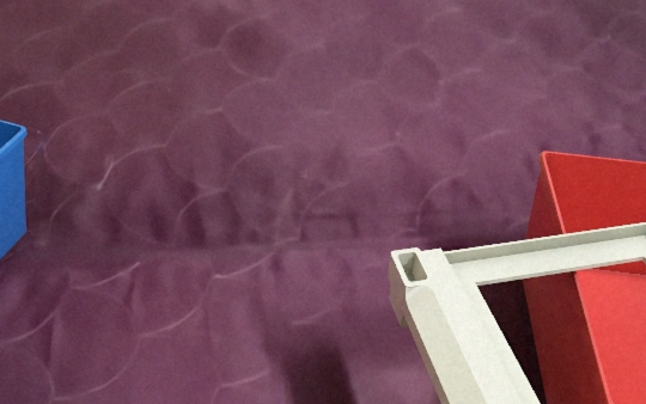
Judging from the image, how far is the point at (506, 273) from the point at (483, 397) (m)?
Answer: approximately 0.146m
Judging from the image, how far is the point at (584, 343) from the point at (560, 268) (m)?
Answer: approximately 0.068m
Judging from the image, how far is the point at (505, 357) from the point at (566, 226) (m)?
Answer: approximately 0.322m
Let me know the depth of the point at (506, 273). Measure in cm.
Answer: approximately 62.2cm
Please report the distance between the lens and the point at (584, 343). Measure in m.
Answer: approximately 0.601m
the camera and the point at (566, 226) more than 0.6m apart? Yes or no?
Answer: yes
